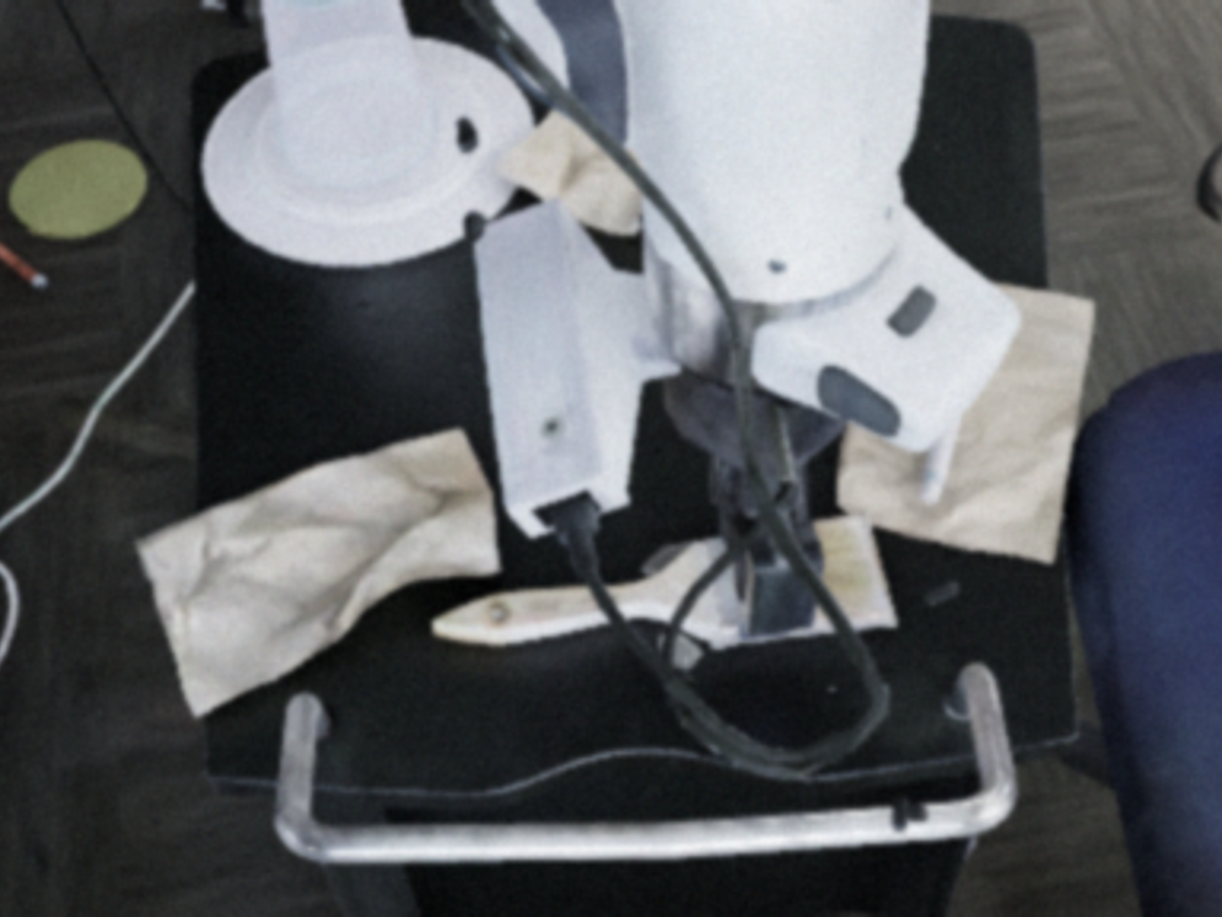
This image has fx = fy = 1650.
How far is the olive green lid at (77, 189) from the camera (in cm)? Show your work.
Real size ≈ 16.3 cm
Edges: (10, 189), (145, 189)
Size in pixels = 145 - 10 = 135 px
Distance = focal length · real size / size in pixels = 1650 · 16.3 / 135 = 199.2 cm
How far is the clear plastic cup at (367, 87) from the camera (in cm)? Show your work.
Real size ≈ 8.0 cm
Edges: (273, 98), (422, 81)
Size in pixels = √((422 - 273)² + (98 - 81)²) = 150 px
Distance = focal length · real size / size in pixels = 1650 · 8.0 / 150 = 88.0 cm
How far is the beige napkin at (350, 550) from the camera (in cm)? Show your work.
Real size ≈ 16.2 cm
Edges: (165, 627), (493, 491)
Size in pixels = √((493 - 165)² + (627 - 491)²) = 355 px
Distance = focal length · real size / size in pixels = 1650 · 16.2 / 355 = 75.3 cm
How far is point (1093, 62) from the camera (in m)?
2.056
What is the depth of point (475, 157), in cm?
93.0
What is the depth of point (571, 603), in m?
0.749
